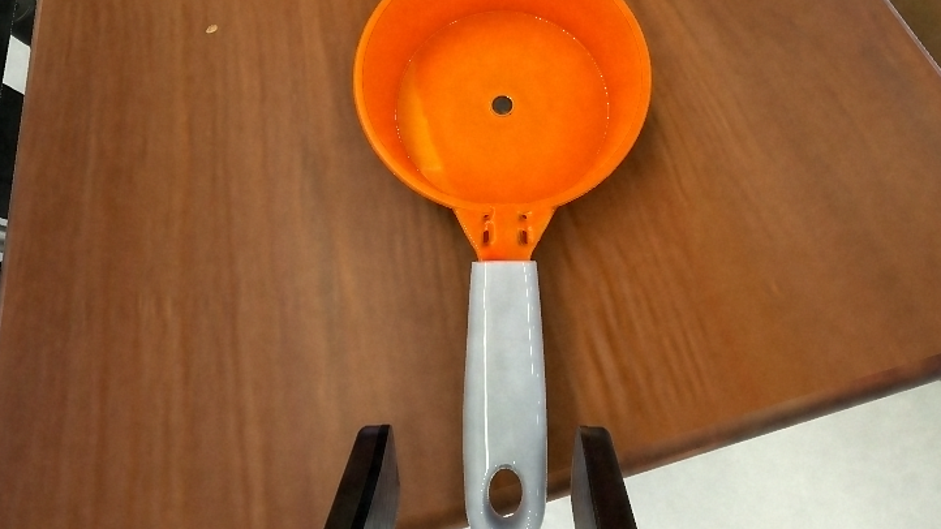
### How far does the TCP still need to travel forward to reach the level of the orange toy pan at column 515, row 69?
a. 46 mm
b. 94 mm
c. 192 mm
b

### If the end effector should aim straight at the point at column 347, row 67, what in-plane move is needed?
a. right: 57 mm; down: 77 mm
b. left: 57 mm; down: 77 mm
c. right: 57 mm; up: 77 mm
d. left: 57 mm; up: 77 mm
d

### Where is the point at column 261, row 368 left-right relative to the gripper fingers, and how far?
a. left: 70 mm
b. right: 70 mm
a

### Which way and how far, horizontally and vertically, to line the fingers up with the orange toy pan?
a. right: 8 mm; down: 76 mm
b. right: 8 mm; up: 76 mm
b

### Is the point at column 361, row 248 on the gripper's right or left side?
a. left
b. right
a

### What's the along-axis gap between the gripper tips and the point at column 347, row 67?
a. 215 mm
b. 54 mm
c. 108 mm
c

